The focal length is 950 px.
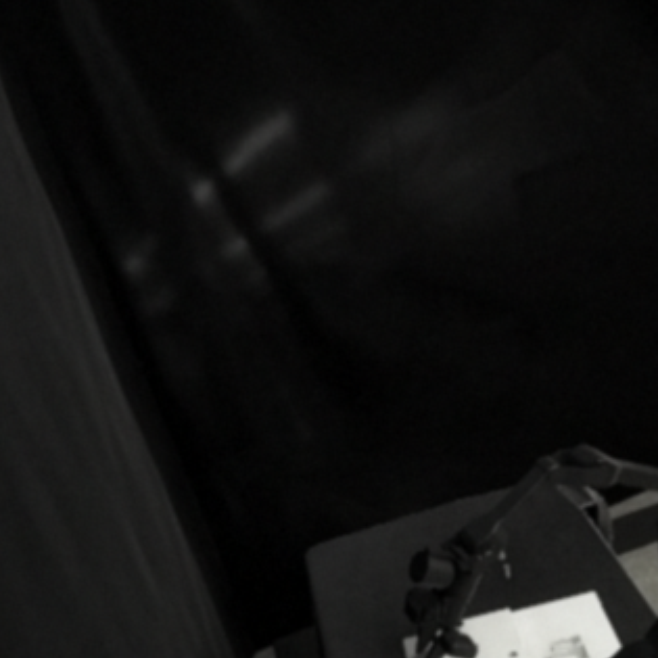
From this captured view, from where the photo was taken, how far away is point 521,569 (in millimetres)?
1962

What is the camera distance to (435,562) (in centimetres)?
168.6

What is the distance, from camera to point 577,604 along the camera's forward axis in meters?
1.823

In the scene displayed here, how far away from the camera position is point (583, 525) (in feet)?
6.662

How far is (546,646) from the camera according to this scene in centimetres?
175.2

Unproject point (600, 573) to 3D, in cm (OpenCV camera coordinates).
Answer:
(54.1, 49.1, 189.3)

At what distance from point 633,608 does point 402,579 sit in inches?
18.95

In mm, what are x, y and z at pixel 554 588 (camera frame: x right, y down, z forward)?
(449, 519, 1890)

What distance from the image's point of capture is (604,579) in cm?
187.5

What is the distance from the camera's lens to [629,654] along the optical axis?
4.421 ft

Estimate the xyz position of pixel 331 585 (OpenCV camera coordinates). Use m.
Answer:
(0.005, 0.564, 2.067)

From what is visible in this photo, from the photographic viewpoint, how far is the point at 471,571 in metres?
1.717

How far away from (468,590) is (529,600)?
22.2 cm

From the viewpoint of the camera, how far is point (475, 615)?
1880 mm

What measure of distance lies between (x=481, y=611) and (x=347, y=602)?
0.950 ft
